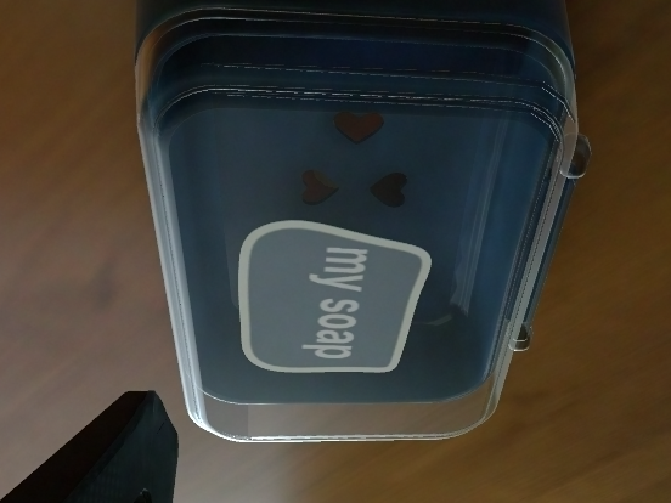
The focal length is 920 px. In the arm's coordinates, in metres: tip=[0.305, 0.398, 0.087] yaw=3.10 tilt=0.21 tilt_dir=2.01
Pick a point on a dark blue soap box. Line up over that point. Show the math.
Dark blue soap box: at (423, 74)
Going straight down, the gripper lands at: (445, 175)
Error right in the image ≈ -0.004 m
Error up in the image ≈ 0.019 m
Image right, in the arm's axes = (cos(yaw), sin(yaw)) = (cos(3.10), sin(3.10)) = (-0.999, 0.042)
Image up, in the arm's axes = (-sin(yaw), cos(yaw)) = (-0.042, -0.999)
Move = error right × image right + error up × image up = -0.004 × (-0.999, 0.042) + 0.019 × (-0.042, -0.999) = (0.003, -0.019) m
Goal = tip + move = (0.305, 0.398) + (0.003, -0.019) = (0.308, 0.379) m
Distance to move = √(0.003² + (-0.019)²) = 0.019 m
Lined up before the move (within 0.02 m)? 0.019 < 0.02, so yes
